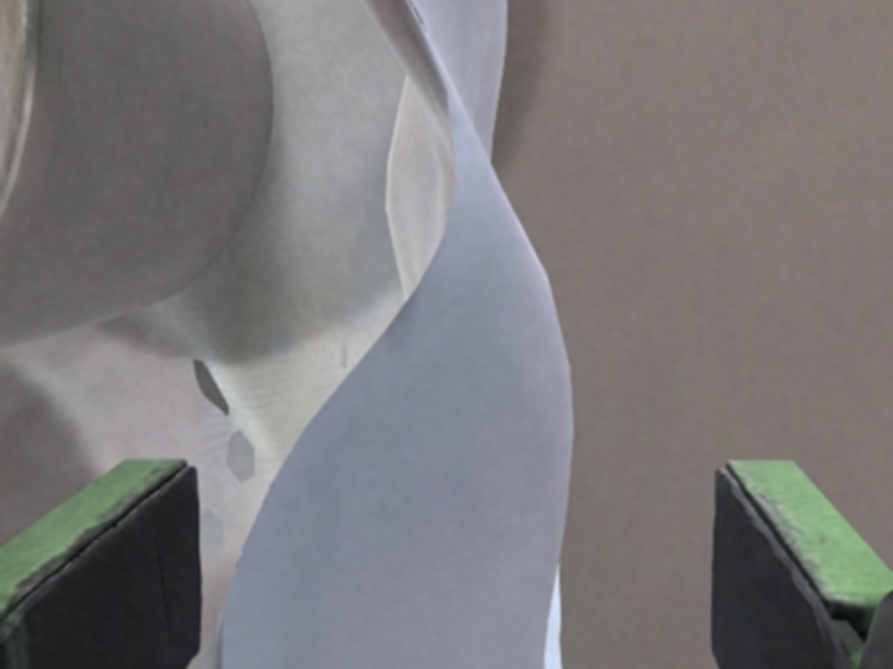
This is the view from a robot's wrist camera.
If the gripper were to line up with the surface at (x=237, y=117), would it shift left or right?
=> left
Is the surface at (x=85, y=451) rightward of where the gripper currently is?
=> no
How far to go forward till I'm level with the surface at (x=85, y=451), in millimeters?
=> 371 mm
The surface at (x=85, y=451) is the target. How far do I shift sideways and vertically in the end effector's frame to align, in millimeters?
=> left by 211 mm and down by 89 mm
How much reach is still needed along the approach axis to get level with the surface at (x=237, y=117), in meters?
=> 0.321 m
